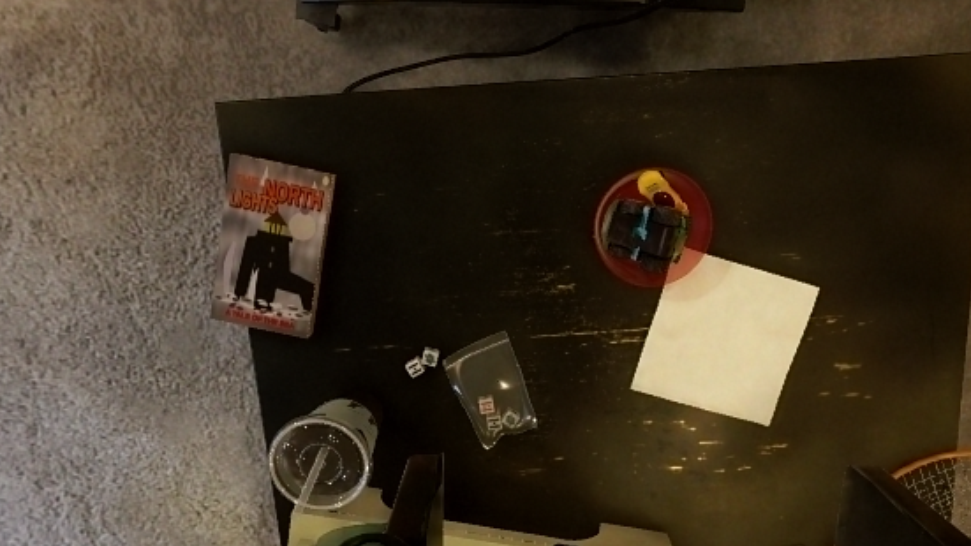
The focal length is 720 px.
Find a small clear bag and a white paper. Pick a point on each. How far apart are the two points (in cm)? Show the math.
Small clear bag: at (492, 388), depth ≈ 79.4 cm
White paper: at (730, 353), depth ≈ 80.6 cm
Offset in the image plane ≈ 26.8 cm
Depth offset = 80.6 − 79.4 = 1.2 cm
Total distance = √(offset in the image plane² + depth offset²) = √(26.8² + 1.2²) = 26.8 cm
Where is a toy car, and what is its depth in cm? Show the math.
Position in the image: (656, 250)
Edges: (602, 225), (683, 245)
Span in pixels = √((683 − 602)² + (245 − 225)²) = 83 px
Actual span ≈ 8.6 cm
Depth = focal length × actual span ÷ span in pixels = 720 × 8.6 ÷ 83 = 74.6 cm
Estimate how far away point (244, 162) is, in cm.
73.2
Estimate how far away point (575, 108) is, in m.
0.746
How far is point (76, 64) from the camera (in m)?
1.092
